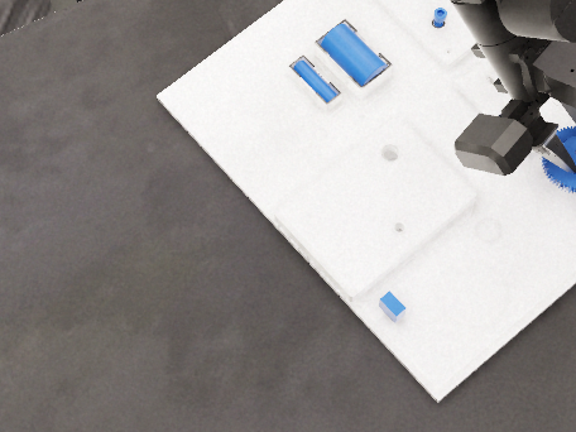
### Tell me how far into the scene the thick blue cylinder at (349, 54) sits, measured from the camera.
Approximately 1.4 meters.

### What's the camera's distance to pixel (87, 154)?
Approximately 1.4 meters.

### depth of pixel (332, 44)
Approximately 1.4 meters.

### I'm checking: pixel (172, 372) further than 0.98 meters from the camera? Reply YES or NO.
YES.

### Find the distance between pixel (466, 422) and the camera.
Approximately 1.3 meters.

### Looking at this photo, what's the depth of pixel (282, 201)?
Approximately 1.4 meters.

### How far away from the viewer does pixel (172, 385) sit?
Approximately 1.3 meters.

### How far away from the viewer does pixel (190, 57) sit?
Approximately 1.4 meters.

